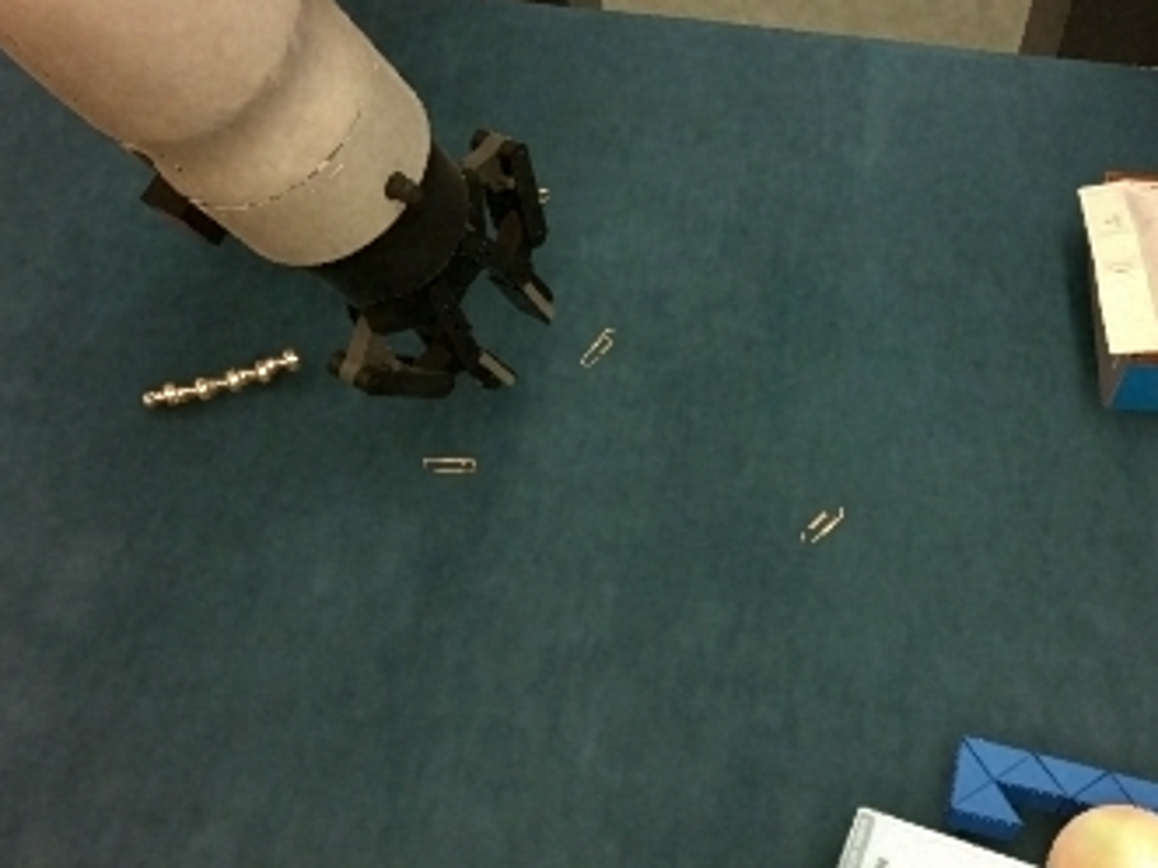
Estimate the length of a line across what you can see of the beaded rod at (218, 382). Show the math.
Actual size ≈ 7.9 cm
Endpoints: (145, 402), (296, 361)
Size in pixels = √((296 − 145)² + (402 − 361)²) = 156 px
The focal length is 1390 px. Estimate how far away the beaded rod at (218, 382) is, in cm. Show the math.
Distance from the camera = focal length × actual size ÷ size in pixels = 1390 × 7.9 ÷ 156 = 70.4 cm
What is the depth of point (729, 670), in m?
0.668
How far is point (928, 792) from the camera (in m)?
0.639
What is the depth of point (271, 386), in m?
0.746
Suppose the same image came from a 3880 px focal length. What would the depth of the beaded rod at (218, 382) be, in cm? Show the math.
Distance from the camera = focal length × actual size ÷ size in pixels = 3880 × 7.9 ÷ 156 = 196.5 cm
